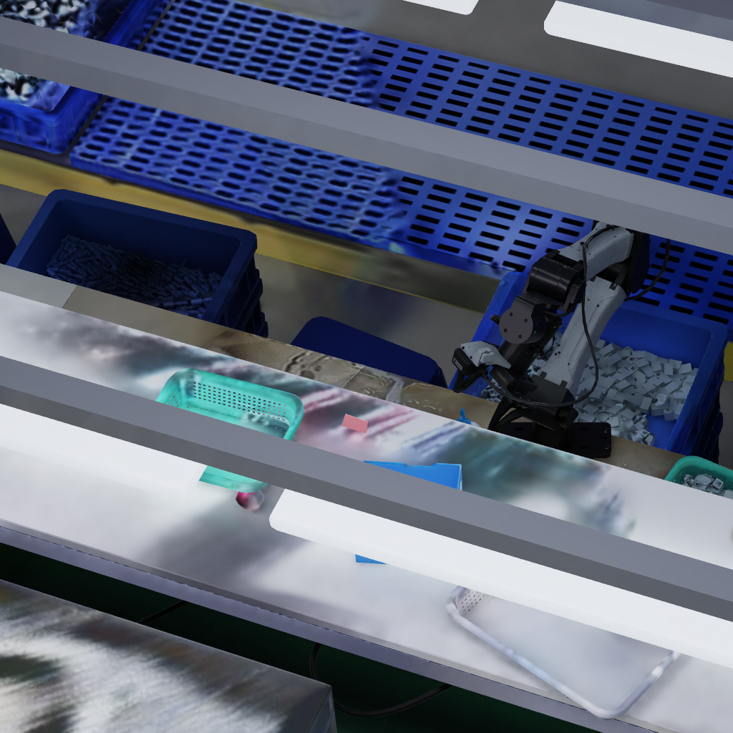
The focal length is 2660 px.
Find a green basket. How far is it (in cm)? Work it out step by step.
Pixel: (292, 414)
Edge pixels: (167, 380), (302, 420)
Span in pixels = √((302 - 167)² + (420 - 380)²) = 141 px
Actual span ≈ 21.3 cm
Depth = focal length × actual span / span in pixels = 2660 × 21.3 / 141 = 401.8 cm
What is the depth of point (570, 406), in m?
4.347
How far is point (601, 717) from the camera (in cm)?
348.0
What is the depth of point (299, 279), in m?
5.753
